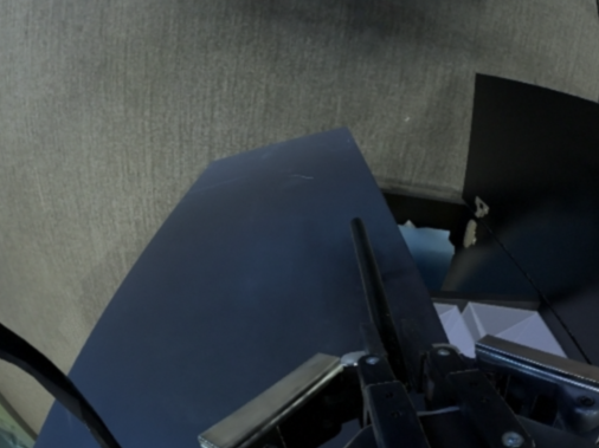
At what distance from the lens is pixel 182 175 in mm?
859

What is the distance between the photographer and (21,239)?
96.6 centimetres

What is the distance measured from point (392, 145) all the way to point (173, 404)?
76.6 cm

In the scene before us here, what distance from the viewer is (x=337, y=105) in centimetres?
76.9

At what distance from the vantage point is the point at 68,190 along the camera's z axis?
87.9 centimetres

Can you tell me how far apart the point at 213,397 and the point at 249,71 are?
2.368ft

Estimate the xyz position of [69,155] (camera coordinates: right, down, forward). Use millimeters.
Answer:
(-679, -210, 825)

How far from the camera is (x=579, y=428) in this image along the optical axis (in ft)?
0.198

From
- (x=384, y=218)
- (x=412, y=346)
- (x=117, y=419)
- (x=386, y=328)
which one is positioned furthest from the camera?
(x=384, y=218)

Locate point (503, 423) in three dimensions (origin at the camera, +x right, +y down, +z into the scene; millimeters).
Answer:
(50, 49, 62)

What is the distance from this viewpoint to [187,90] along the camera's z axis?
0.753 m

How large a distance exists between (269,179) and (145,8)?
0.583 metres

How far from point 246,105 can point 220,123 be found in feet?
0.258

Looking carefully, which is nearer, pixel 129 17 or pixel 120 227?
pixel 129 17

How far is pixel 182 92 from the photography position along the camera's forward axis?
0.756 metres

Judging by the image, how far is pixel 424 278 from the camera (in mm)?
771

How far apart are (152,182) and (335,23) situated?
0.622m

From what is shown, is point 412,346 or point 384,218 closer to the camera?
point 412,346

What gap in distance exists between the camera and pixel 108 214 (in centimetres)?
91.6

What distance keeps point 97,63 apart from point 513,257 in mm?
1058

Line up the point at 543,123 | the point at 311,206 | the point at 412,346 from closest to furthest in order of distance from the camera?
the point at 412,346 < the point at 311,206 < the point at 543,123

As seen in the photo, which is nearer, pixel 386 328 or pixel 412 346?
pixel 412 346

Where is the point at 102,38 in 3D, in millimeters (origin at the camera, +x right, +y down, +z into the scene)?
(-509, -480, 677)
